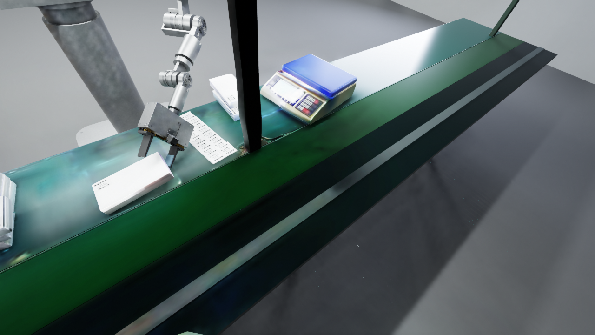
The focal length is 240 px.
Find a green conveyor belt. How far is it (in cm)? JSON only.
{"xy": [187, 206], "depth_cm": 70.8}
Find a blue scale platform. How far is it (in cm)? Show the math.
Position in the image: (310, 64)
Edge pixels: (291, 61), (346, 88)
Size in pixels = sqrt((346 - 291)^2 + (88 - 61)^2) = 61 px
Physical size ≈ 29.4 cm
Depth = focal length * physical size / size in pixels = 240 * 29.4 / 61 = 115.7 cm
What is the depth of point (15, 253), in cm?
58.2
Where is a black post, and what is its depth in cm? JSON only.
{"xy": [248, 78], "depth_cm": 63.4}
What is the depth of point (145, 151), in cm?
67.6
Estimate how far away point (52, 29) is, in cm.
73.8
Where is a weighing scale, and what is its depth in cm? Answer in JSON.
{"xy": [315, 103], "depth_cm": 97.9}
